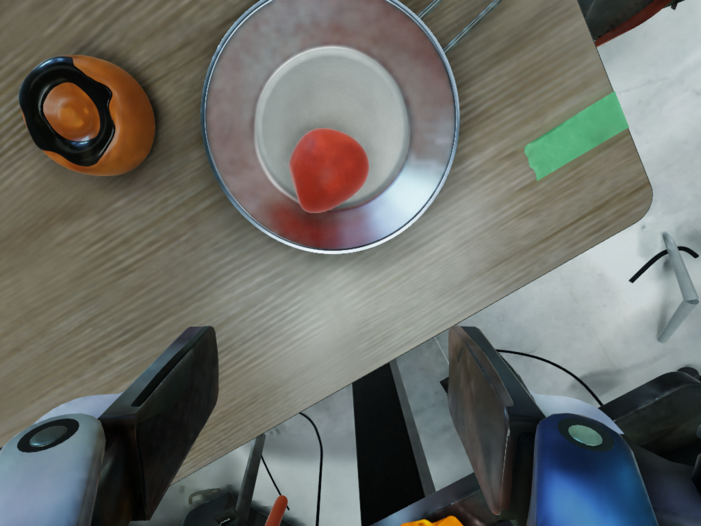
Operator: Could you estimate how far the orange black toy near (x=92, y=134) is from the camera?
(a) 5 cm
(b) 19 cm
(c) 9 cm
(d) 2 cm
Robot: b
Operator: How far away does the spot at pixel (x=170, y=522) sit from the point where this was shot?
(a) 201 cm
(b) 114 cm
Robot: b
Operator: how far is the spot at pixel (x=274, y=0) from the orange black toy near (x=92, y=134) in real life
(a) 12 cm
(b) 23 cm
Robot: a
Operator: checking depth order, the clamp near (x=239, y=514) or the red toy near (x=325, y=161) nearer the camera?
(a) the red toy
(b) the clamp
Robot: a
